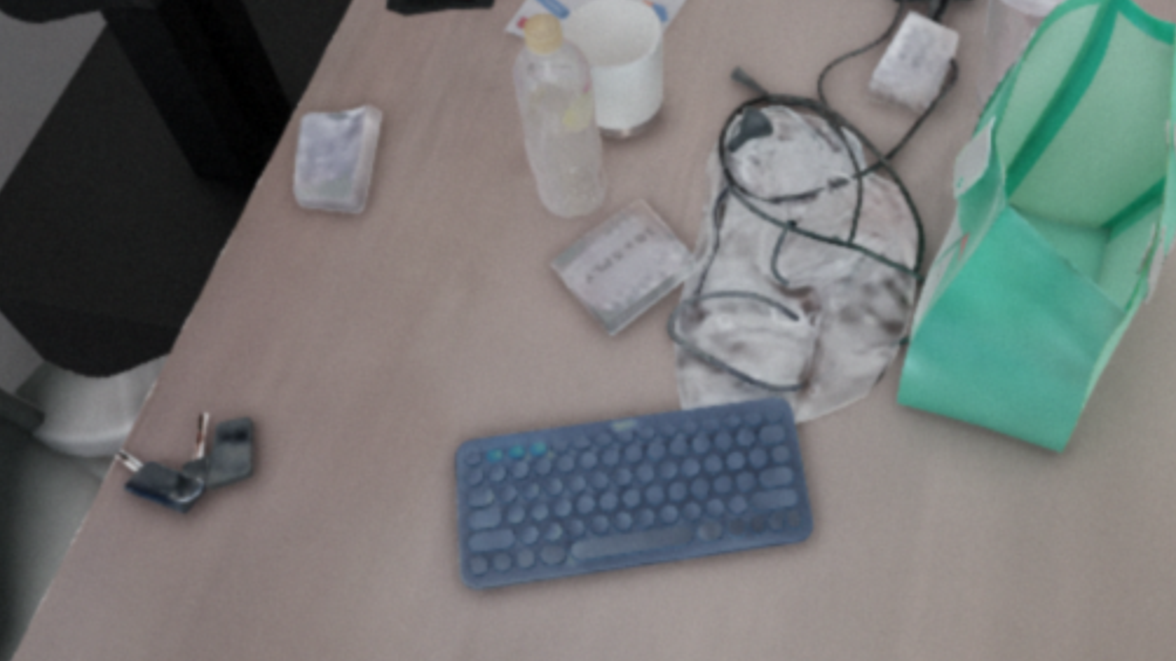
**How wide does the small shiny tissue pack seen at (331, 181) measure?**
67 millimeters

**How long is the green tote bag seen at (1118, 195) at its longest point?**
347 millimeters

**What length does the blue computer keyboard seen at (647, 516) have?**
273 millimeters

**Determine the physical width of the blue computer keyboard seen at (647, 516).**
121 millimeters

